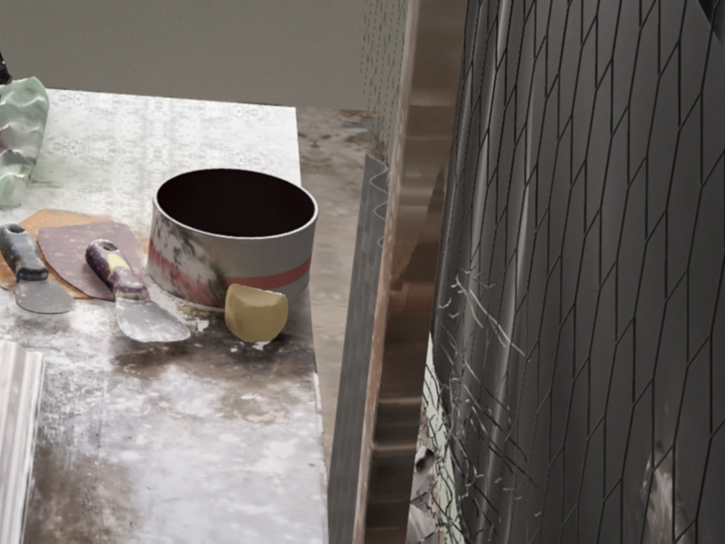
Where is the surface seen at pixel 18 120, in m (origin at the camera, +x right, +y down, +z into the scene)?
(-0.386, -0.170, 3.147)

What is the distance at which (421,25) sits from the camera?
206.3cm

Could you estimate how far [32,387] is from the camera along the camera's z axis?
258.3 centimetres

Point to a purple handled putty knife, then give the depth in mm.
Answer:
(108, 263), 2822 mm

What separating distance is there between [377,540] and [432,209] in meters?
0.29

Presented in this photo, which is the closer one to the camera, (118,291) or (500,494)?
(118,291)

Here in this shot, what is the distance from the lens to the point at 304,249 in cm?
284.1

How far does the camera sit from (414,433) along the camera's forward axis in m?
2.21

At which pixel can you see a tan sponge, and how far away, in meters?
(256,313), 2.740 meters

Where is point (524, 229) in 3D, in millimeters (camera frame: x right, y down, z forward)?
(220, -57, 3789)

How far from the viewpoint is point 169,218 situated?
2.81m

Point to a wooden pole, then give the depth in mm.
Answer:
[428,158], 2110 mm

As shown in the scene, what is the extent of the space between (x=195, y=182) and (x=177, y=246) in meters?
0.14

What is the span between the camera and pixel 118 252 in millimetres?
2852

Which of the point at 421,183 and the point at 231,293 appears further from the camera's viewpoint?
the point at 231,293

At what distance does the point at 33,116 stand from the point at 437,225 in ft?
3.67

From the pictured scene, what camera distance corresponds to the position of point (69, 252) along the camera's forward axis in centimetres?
287.9

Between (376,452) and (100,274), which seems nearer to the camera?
(376,452)

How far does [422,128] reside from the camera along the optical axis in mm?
2098

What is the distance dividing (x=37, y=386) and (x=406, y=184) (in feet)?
1.98

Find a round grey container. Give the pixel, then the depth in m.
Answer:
(189, 256), 2.805 m

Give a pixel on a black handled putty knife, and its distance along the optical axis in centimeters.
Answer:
(31,276), 279.6 centimeters
